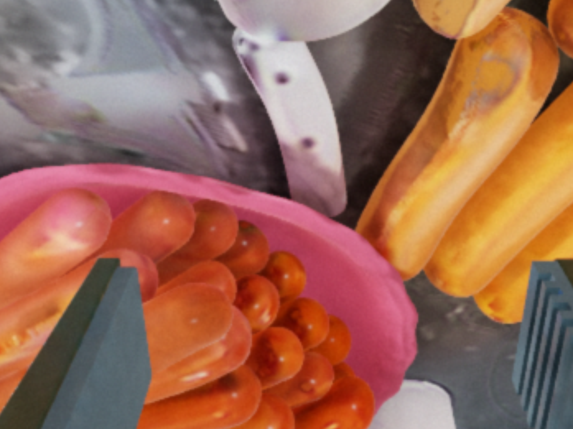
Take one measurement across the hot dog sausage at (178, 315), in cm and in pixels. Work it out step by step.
Actual size ≈ 2.2 cm
Edges: (166, 292), (197, 350)
Apparent size = sqrt((197 - 166)^2 + (350 - 292)^2) = 66 px
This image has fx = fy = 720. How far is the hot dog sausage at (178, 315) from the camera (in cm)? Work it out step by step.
Distance = focal length * actual size / apparent size = 720 * 2.2 / 66 = 24.0 cm
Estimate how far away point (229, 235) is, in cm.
27.0
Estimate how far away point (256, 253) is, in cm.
28.6
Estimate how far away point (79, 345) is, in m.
0.095
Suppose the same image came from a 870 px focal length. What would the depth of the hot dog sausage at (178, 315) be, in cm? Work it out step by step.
Distance = focal length * actual size / apparent size = 870 * 2.2 / 66 = 29.0 cm
